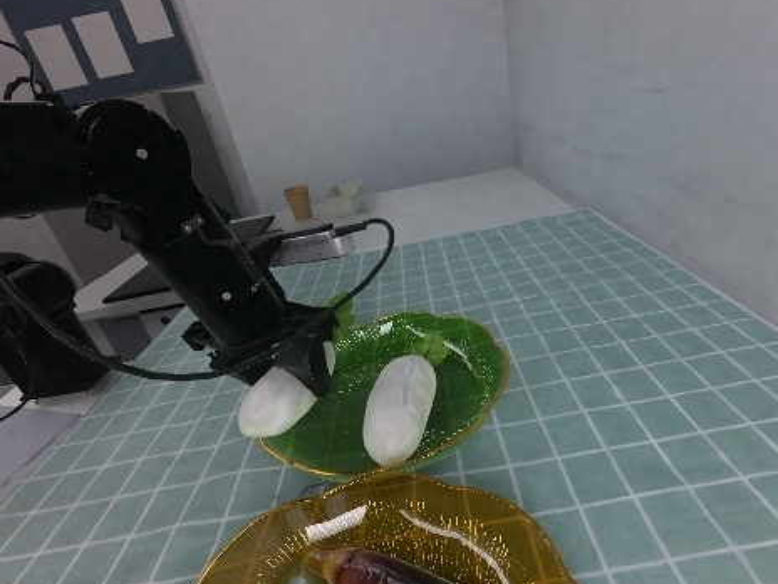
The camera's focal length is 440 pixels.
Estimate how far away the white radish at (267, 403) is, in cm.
36.7
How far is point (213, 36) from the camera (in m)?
1.29
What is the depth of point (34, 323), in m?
0.53
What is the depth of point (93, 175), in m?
0.24
